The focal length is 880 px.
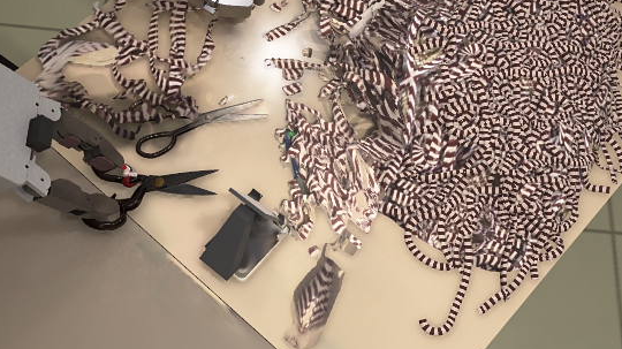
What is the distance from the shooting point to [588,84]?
4.635 feet

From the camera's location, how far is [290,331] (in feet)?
4.055

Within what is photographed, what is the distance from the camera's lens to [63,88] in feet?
4.551

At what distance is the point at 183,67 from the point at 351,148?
307 millimetres

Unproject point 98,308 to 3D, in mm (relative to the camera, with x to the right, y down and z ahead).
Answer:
(-299, 188, 1239)

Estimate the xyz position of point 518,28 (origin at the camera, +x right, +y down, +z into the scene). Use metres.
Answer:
(0.339, -0.239, 1.437)

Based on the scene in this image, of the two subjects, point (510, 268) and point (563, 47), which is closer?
point (510, 268)

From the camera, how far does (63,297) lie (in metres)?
1.242

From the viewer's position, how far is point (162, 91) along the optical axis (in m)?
1.396

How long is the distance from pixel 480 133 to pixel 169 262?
0.506m

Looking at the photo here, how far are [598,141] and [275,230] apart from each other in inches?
21.11

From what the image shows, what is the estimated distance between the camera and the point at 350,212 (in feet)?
4.350

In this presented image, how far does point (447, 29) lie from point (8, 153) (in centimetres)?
68.3

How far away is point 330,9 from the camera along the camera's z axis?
4.896 ft

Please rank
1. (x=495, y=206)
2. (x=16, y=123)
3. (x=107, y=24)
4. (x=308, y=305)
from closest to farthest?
(x=16, y=123), (x=308, y=305), (x=495, y=206), (x=107, y=24)

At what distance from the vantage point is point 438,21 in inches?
55.50

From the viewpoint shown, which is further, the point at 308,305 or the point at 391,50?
the point at 391,50
